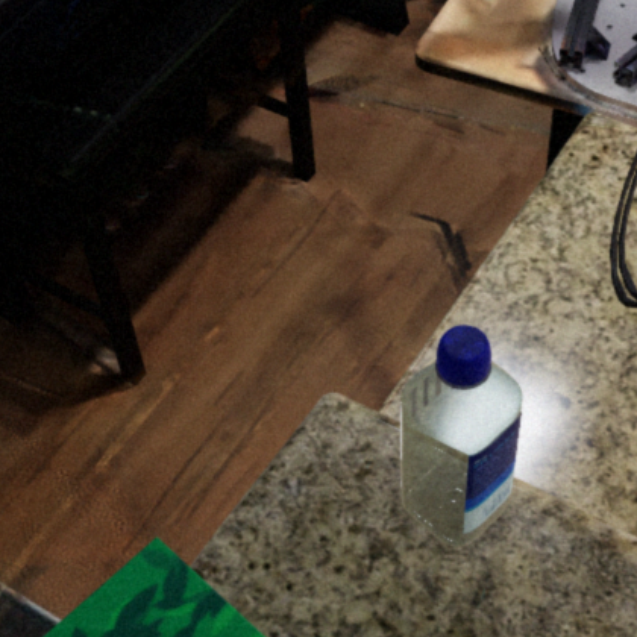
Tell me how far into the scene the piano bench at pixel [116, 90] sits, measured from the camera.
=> 1.827 metres.
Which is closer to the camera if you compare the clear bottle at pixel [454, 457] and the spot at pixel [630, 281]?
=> The clear bottle at pixel [454, 457].
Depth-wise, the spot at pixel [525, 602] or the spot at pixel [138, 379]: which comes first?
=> The spot at pixel [525, 602].
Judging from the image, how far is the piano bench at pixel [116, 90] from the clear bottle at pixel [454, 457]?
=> 1.225 metres.
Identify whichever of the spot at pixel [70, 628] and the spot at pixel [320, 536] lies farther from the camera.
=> The spot at pixel [320, 536].
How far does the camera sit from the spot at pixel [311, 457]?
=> 0.877 metres.
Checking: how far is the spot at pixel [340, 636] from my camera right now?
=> 0.794 metres.
